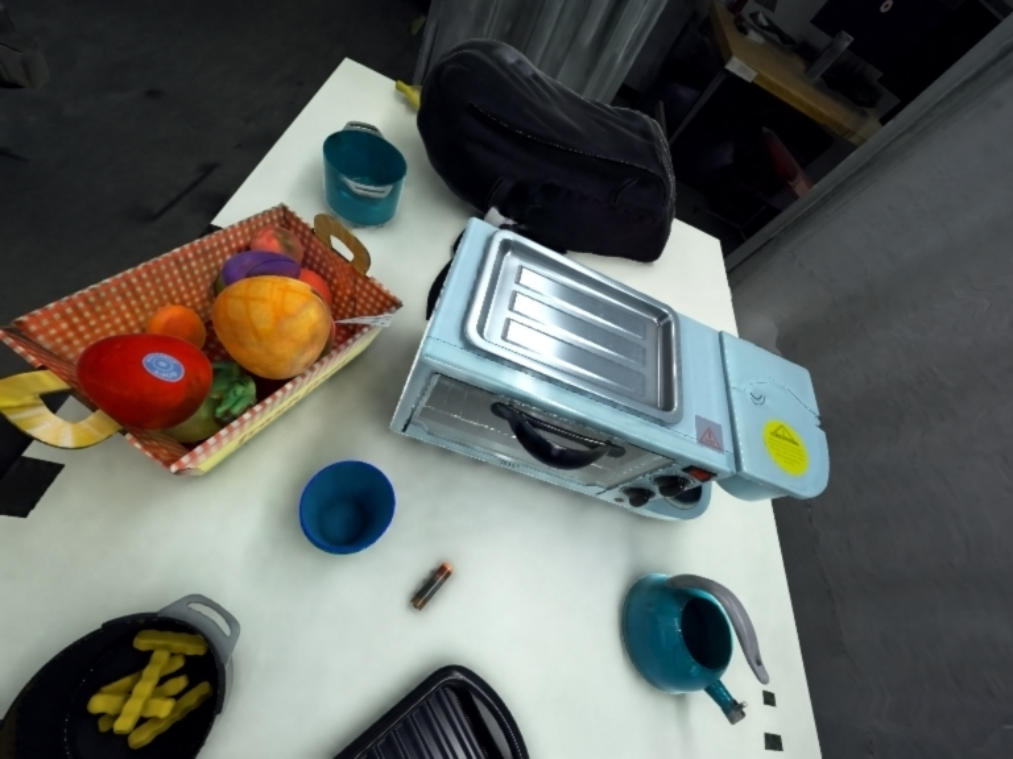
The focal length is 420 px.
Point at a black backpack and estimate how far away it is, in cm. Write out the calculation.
Position in the image: (584, 183)
Edges: (421, 94), (671, 222)
Size in the image = sqrt((671 - 421)^2 + (222 - 94)^2) = 281 px
Actual size ≈ 47.6 cm
Distance from the camera = focal length * actual size / size in the image = 420 * 47.6 / 281 = 71.1 cm
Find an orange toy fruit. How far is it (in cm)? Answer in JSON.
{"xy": [289, 324], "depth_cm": 35.3}
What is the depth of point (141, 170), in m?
1.390
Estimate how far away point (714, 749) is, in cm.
47.4
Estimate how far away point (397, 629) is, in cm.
41.5
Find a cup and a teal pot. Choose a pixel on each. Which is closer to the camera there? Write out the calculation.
Cup: at (330, 506), depth ≈ 42.7 cm
Teal pot: at (351, 168), depth ≈ 65.3 cm
Compare the depths: 42.7 < 65.3
Answer: cup
